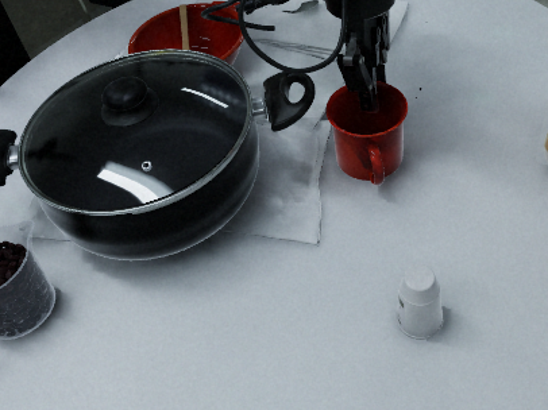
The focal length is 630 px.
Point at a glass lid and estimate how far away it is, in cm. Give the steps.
Position in the image: (85, 157)
Edge pixels: (20, 172), (250, 95)
Size in pixels = √((250 - 20)² + (172 - 95)²) = 243 px
Real size ≈ 24.0 cm
Distance = focal length · real size / size in pixels = 630 · 24.0 / 243 = 62.2 cm
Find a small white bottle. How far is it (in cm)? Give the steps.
Position in the image: (425, 305)
Edge pixels: (398, 302), (441, 302)
Size in pixels = 441 - 398 = 43 px
Real size ≈ 3.8 cm
Distance = focal length · real size / size in pixels = 630 · 3.8 / 43 = 55.7 cm
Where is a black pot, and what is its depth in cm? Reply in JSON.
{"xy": [215, 196], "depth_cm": 62.9}
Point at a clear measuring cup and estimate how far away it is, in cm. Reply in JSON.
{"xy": [14, 312], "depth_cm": 58.7}
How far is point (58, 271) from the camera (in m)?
0.671
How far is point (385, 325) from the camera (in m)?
0.595
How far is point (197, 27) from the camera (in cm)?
92.4
